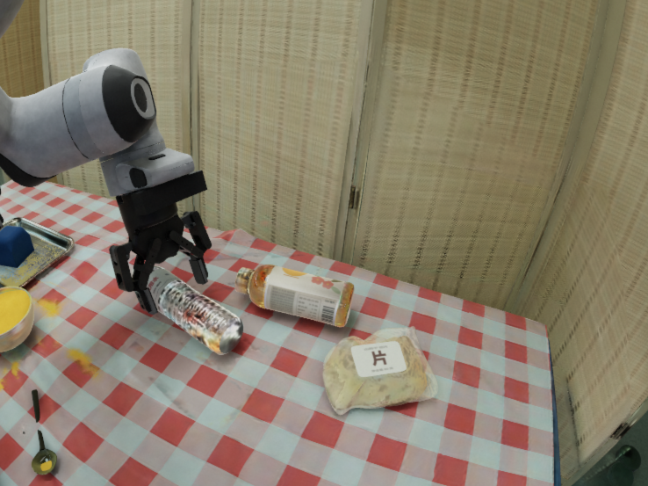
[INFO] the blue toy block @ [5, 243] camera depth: 57.3 cm
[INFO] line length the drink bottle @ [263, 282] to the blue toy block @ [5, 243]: 49.5 cm
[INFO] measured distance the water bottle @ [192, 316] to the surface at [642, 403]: 110.0 cm
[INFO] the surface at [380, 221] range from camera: 75.1 cm
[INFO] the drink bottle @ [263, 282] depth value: 56.2 cm
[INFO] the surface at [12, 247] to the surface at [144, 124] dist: 44.8 cm
